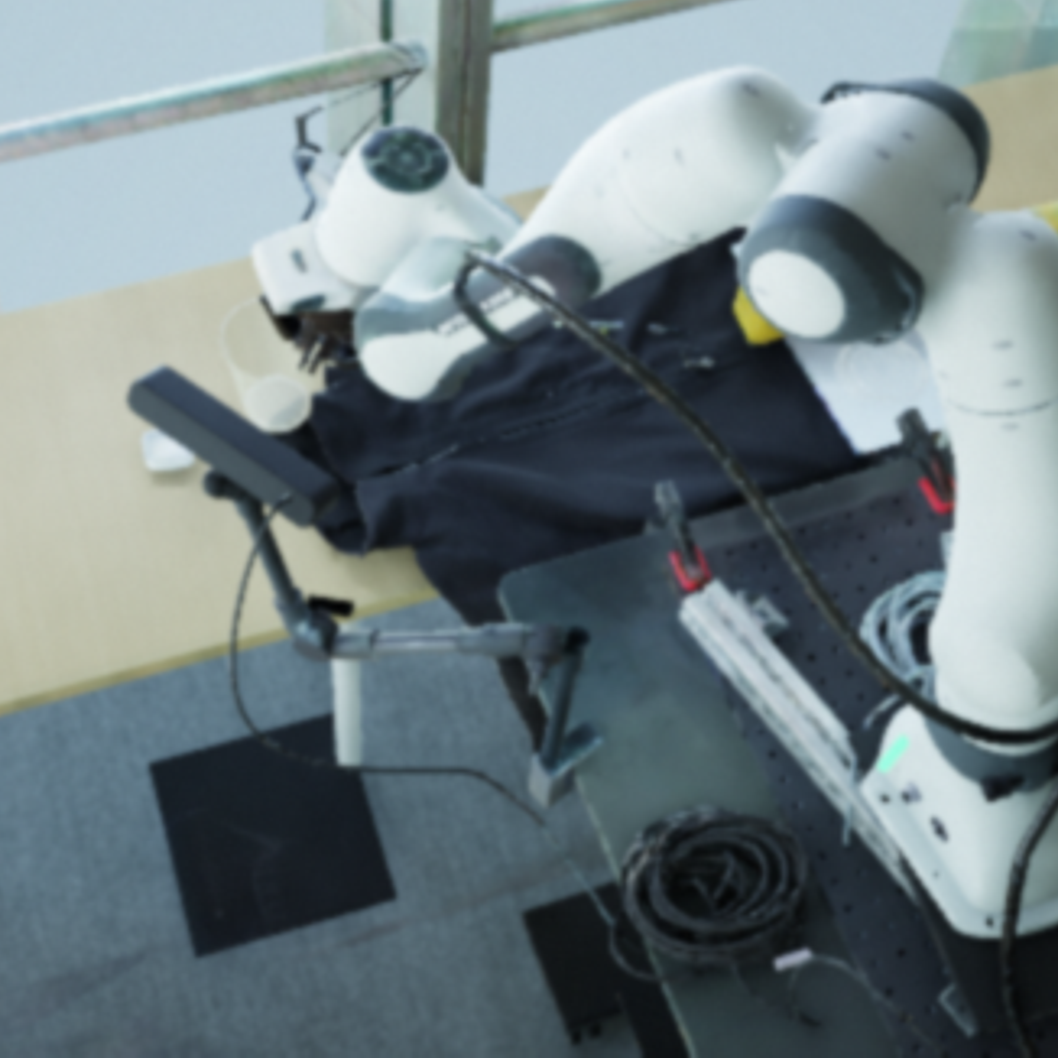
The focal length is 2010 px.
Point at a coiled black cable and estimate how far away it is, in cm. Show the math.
Location: (751, 949)
Edges: (623, 894), (807, 894)
Size in the image = 807 − 623 = 184 px
True size ≈ 15.5 cm
Depth = focal length × true size / size in the image = 2010 × 15.5 / 184 = 169.3 cm
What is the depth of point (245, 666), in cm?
271.9
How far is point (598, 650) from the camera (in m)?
1.86
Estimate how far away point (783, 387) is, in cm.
211.7
